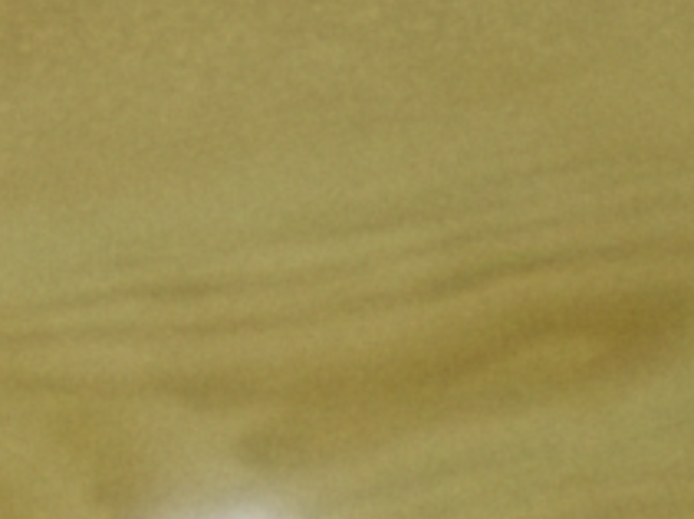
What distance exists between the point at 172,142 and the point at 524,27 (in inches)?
4.10

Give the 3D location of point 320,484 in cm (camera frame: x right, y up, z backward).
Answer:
(-0.6, -5.1, -24.0)

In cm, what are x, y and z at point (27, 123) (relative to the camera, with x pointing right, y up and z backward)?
(-8.6, 3.7, -29.1)

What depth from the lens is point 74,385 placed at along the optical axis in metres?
0.251

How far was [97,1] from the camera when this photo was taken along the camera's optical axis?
31.4cm

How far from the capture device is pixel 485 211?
0.279 meters

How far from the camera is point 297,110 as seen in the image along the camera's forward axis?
0.967ft

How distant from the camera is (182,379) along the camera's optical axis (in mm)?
253

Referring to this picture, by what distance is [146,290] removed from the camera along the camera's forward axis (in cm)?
26.5

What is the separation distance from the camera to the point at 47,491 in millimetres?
238

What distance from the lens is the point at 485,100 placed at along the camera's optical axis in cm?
29.8

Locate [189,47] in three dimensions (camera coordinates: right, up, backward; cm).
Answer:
(-4.4, 5.9, -30.5)

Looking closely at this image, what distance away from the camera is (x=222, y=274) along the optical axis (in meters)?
0.268
